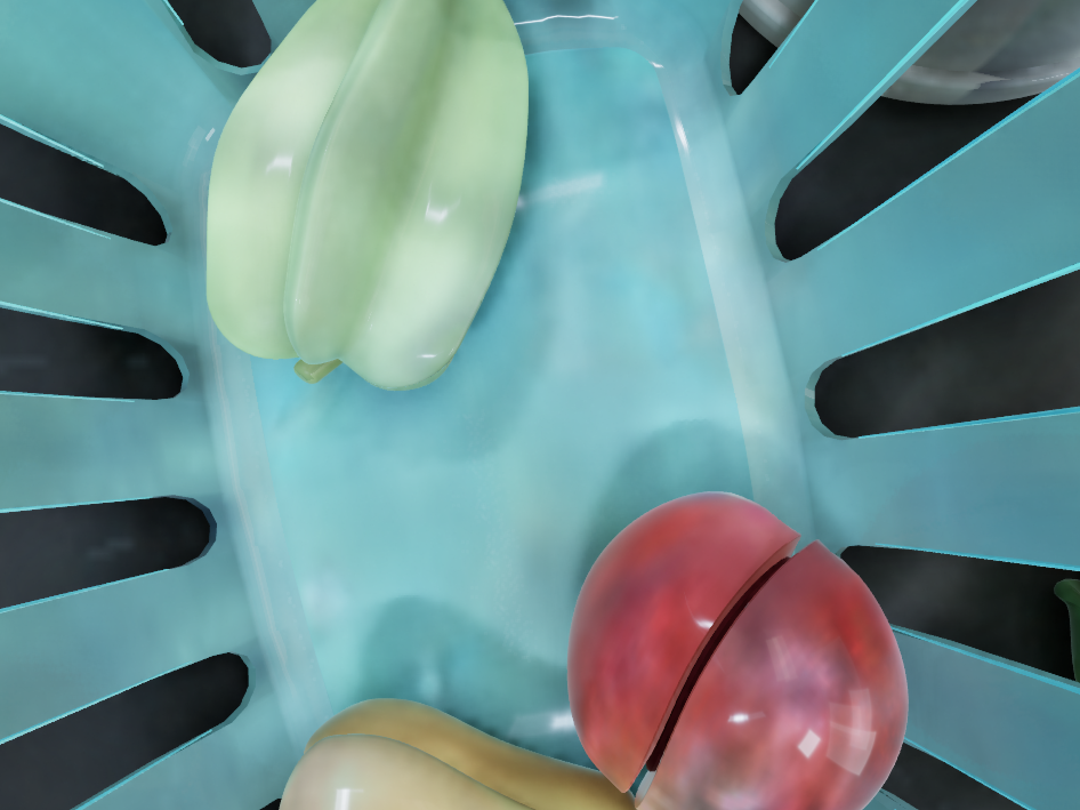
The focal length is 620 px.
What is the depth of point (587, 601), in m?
0.10
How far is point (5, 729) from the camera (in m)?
0.09
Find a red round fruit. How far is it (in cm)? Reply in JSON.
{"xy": [766, 665], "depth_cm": 7.5}
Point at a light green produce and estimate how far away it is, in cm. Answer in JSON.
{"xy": [332, 216], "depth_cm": 8.6}
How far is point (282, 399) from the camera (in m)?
0.14
